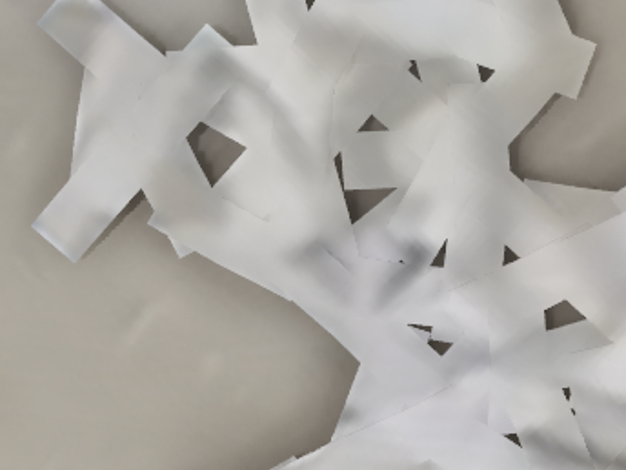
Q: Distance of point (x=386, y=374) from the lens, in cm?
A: 15.9 cm
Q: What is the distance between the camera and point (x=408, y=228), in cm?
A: 15.8 cm
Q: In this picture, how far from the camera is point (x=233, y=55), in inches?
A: 6.2 in
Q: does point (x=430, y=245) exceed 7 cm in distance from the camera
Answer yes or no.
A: yes
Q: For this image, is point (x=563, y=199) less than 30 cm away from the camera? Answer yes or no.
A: yes
